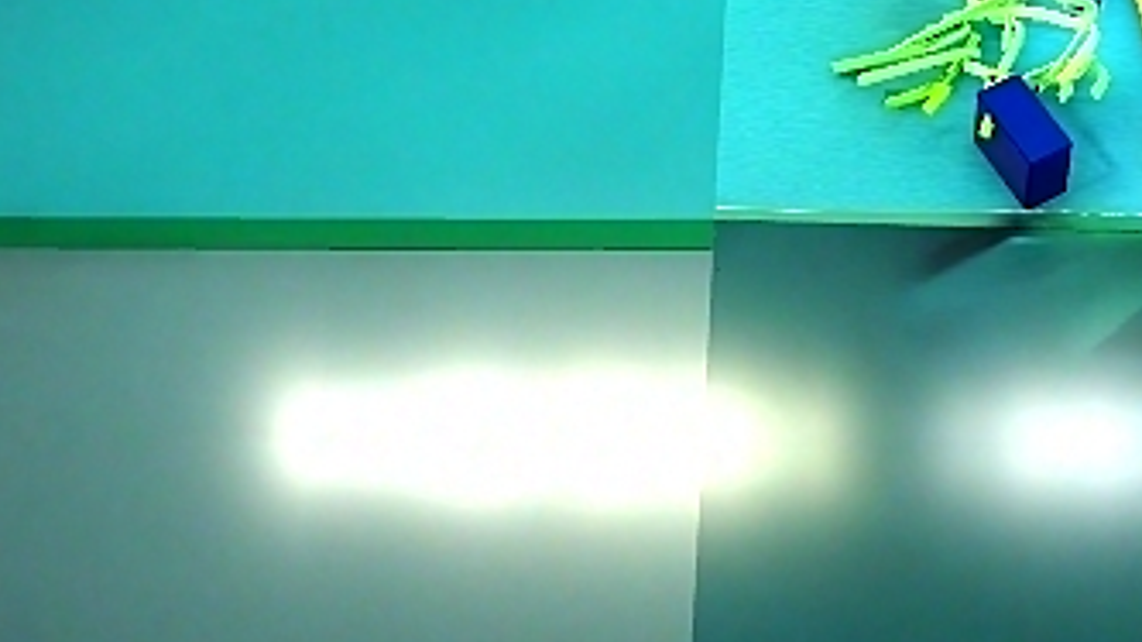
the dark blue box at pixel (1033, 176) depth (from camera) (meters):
2.5
